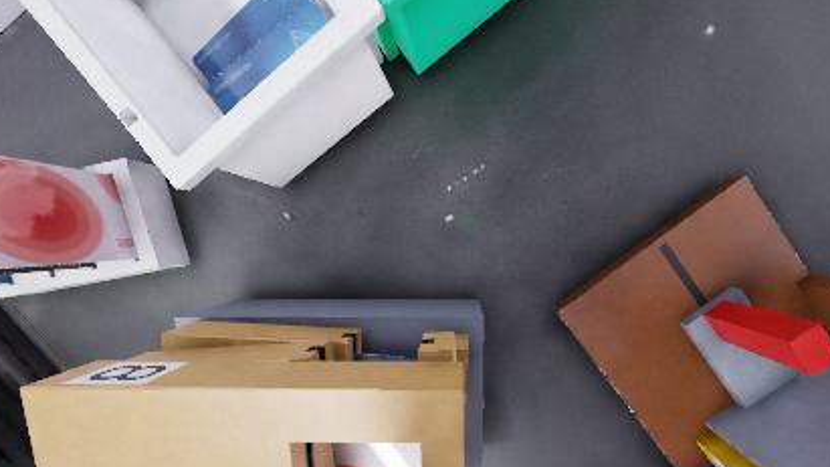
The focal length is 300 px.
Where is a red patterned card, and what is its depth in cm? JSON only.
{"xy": [1, 235], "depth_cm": 14.2}
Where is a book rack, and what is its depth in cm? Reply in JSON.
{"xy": [683, 320], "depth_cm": 20.6}
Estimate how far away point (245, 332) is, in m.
0.160
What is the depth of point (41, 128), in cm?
21.4
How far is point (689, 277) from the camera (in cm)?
20.3
